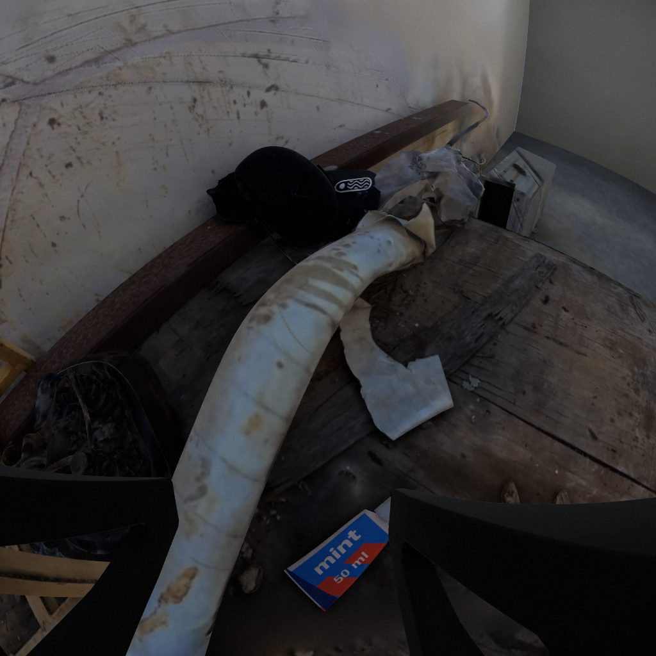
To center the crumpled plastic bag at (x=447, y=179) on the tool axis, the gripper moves 6.8 inches to the right and 9.8 inches up.
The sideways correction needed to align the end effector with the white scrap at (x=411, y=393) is 3.7 inches to the right.
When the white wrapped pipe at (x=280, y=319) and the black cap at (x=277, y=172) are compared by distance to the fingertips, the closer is the white wrapped pipe.
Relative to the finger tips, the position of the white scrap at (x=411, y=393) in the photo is higher.
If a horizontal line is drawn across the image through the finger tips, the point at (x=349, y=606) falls below it.
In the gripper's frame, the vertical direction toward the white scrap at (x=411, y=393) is down.
